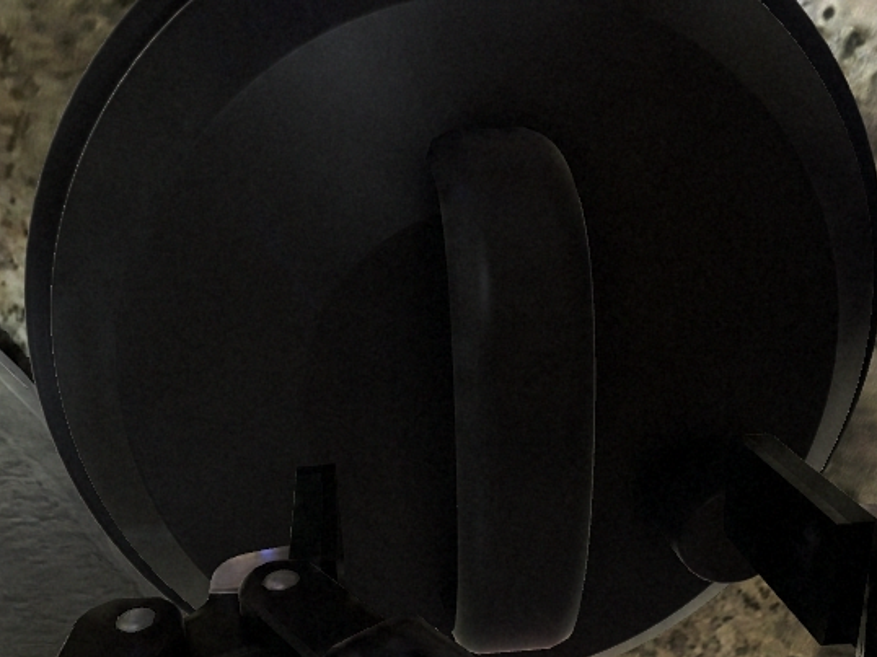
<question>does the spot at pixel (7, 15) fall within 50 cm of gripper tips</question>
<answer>yes</answer>
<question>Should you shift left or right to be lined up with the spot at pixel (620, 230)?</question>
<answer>right</answer>
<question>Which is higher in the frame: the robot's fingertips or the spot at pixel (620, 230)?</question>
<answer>the spot at pixel (620, 230)</answer>
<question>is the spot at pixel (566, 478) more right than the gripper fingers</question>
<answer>yes</answer>
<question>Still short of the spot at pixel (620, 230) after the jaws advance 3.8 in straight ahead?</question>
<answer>no</answer>
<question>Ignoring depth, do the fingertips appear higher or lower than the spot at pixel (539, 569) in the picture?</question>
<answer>higher</answer>
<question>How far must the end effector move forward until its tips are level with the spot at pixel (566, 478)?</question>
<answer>0.2 in</answer>
